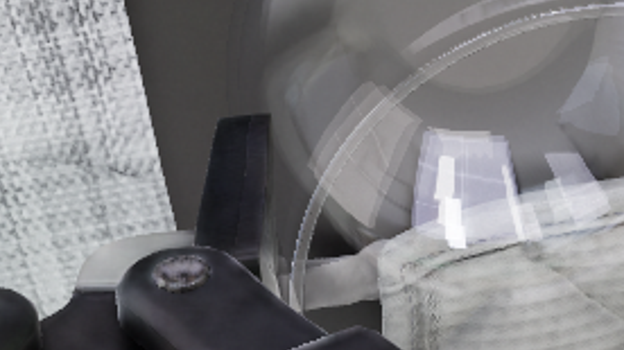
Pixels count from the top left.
checking depth order, the spot at pixel (x=172, y=260) or the spot at pixel (x=145, y=32) nearer the camera?
=> the spot at pixel (x=172, y=260)
checking depth order, the spot at pixel (x=245, y=254) or the spot at pixel (x=35, y=204) nearer the camera?
=> the spot at pixel (x=245, y=254)
Compute the norm of the vector from the spot at pixel (x=91, y=95) to the spot at pixel (x=245, y=254). [millimetres]
=> 157 mm
What is the Euclidean distance between the spot at pixel (x=145, y=32) and the spot at pixel (x=172, y=260)? [millimetres]
=> 159 mm
distance from camera to the spot at pixel (x=19, y=3)? [millimetres]
=> 263 mm
Tell me how far it is between the spot at pixel (x=44, y=254) and the spot at pixel (x=35, y=204). [millimetres]
=> 13 mm
What's the distance to the spot at pixel (x=91, y=95) from the camera position? [millimetres]
=> 274 mm
